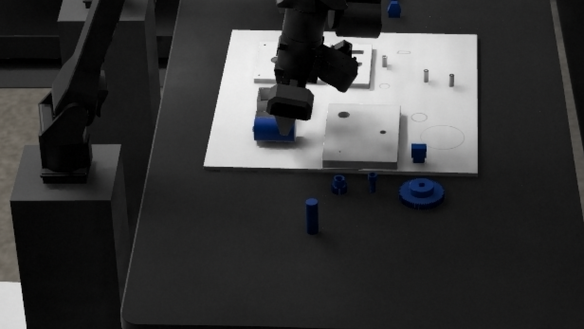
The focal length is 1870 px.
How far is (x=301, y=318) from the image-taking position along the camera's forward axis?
2351 mm

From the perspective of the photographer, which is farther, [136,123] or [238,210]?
[136,123]

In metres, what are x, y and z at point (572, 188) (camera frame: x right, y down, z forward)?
(0.386, 0.033, 2.574)

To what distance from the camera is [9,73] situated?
4536 mm

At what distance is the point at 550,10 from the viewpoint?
2985mm

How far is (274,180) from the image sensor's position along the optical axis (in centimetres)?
260.6

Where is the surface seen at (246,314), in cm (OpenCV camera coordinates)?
(-5.7, 18.9, 236.0)

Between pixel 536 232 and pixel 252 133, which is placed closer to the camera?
pixel 536 232

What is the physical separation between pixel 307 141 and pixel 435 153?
7.25 inches

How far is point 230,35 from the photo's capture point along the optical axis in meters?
2.944

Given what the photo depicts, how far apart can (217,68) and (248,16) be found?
16.6 cm

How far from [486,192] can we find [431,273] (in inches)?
7.85

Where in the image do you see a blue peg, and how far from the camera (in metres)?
(310,223), 2.486 metres

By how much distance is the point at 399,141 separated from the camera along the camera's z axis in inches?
105.06

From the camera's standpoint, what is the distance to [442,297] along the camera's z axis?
2.380m

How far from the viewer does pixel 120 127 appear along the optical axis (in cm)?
310.9

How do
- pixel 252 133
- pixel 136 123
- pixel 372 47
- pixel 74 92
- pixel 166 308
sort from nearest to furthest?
pixel 166 308 → pixel 74 92 → pixel 252 133 → pixel 372 47 → pixel 136 123

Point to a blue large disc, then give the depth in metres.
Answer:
(411,192), 2.549 metres

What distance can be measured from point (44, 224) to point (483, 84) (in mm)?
694
